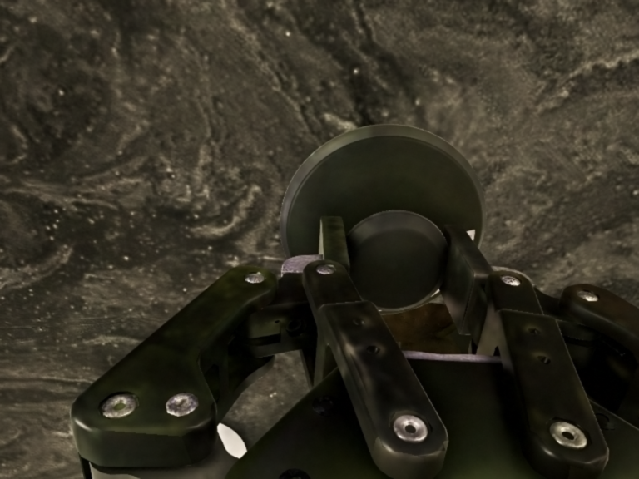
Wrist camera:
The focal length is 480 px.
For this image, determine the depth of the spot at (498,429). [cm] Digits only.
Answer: 8.3
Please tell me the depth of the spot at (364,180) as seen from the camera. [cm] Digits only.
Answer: 17.0
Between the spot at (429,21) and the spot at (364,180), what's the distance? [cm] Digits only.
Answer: 10.6
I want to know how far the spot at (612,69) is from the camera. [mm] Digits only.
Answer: 236
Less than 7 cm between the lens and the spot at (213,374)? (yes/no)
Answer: No
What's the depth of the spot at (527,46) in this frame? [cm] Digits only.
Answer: 23.1
